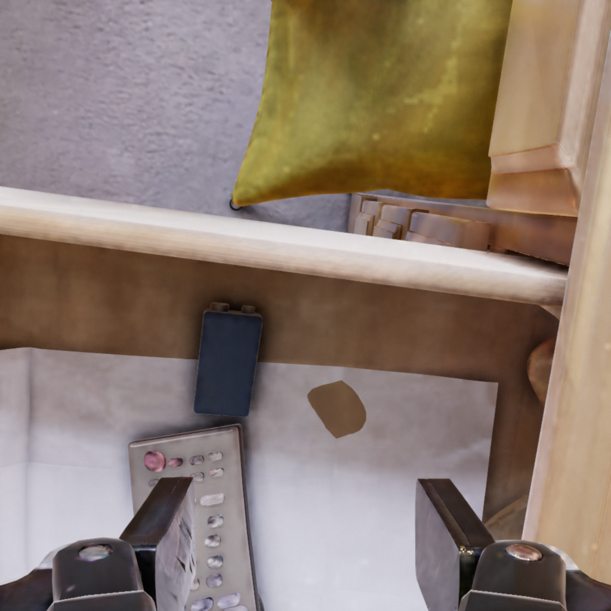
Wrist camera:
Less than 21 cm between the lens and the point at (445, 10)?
No
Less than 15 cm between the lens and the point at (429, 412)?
No
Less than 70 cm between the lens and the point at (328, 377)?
Yes
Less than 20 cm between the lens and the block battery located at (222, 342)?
No
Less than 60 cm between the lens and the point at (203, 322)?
Yes
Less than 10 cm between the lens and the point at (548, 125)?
No
